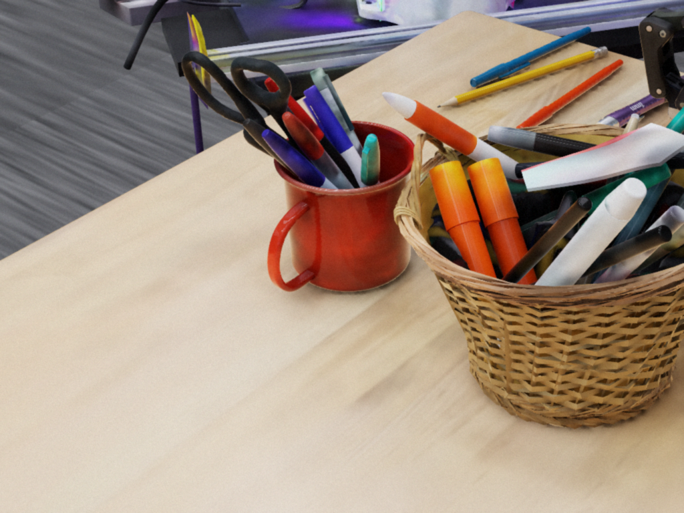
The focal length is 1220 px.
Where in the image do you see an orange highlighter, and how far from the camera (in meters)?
(491,172), 0.662 meters

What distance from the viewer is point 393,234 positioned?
30.48 inches

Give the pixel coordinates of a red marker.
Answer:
(311, 143)

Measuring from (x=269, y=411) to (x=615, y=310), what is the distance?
0.211 m

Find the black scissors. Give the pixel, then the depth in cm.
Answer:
(280,103), 72.6 cm

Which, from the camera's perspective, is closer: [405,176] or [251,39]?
[405,176]

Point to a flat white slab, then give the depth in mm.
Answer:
[625,157], 633 mm

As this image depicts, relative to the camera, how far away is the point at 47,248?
849mm

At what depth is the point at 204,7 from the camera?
146.3 centimetres

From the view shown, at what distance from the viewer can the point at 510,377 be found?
2.188 ft

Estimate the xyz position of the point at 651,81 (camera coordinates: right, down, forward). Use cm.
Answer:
(22.0, -12.4, 86.7)

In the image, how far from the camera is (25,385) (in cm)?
72.7

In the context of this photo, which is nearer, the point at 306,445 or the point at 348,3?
the point at 306,445

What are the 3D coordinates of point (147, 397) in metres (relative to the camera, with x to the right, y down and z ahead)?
(-0.114, 0.083, 0.713)

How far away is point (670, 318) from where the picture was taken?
0.633 meters

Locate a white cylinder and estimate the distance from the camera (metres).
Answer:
(575, 263), 0.580 metres

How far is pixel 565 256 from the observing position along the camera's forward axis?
584mm

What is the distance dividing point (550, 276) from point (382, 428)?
14.4cm

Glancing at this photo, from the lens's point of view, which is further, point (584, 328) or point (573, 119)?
point (573, 119)

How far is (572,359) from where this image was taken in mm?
632

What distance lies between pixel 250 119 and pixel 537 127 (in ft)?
0.561

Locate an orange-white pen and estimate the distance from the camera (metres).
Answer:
[453,134], 0.681 metres

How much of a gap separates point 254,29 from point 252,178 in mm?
445
